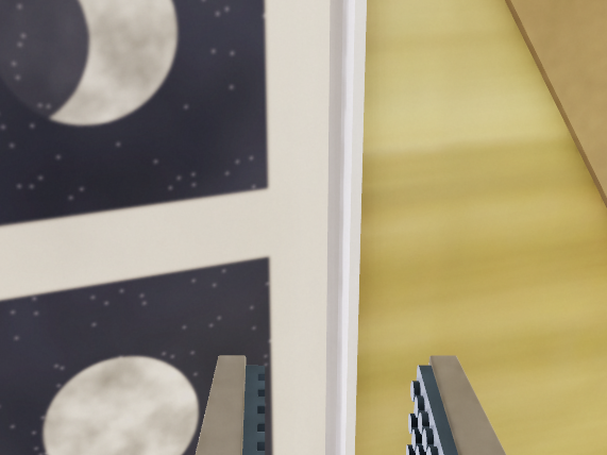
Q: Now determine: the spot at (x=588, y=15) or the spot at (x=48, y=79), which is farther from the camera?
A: spot at (x=588, y=15)
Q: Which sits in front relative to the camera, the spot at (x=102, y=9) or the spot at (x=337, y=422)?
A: spot at (x=102, y=9)
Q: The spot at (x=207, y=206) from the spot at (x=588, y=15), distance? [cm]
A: 8.7
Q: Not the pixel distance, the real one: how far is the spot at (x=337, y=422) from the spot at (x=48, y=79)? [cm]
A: 9.8
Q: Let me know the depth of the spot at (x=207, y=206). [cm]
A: 16.9
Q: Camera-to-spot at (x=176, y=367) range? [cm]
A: 18.0
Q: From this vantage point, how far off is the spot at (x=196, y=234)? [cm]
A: 17.0
